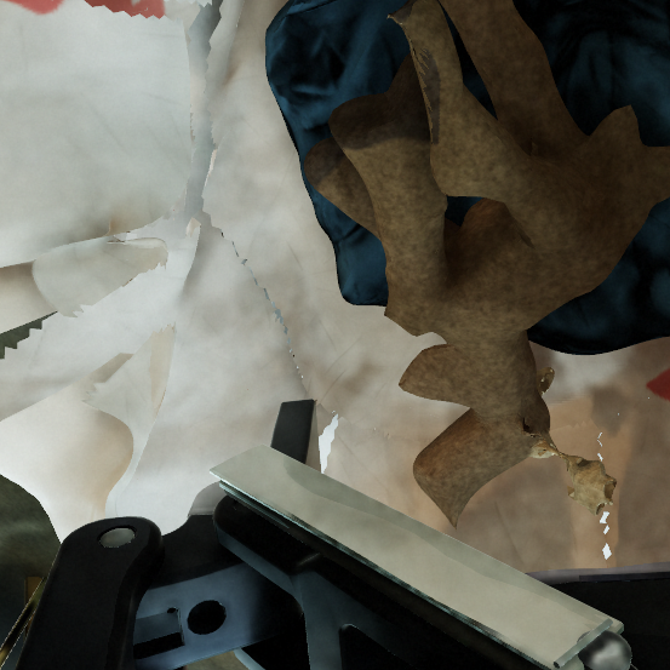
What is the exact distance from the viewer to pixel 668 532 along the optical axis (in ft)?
1.032

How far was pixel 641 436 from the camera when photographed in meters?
0.357

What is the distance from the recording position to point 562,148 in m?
0.268

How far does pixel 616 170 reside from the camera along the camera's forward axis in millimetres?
266

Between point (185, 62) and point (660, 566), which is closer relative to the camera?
point (660, 566)

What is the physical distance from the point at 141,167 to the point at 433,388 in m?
0.150

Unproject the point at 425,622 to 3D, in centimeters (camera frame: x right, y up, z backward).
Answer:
(1.0, -3.1, -8.1)

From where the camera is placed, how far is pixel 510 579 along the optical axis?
0.081m

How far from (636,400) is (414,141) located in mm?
191

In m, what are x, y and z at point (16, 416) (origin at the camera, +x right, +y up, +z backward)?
(-0.109, -0.028, -0.266)

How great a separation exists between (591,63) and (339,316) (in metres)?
0.179

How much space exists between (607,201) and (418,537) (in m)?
0.210

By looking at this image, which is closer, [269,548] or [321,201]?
[269,548]

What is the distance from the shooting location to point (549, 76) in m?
0.266

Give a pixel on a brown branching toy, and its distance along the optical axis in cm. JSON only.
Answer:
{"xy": [544, 181], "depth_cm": 25.1}

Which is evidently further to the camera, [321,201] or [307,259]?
[307,259]

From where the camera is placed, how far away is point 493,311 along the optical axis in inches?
11.45

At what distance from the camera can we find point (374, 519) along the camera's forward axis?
0.309 ft
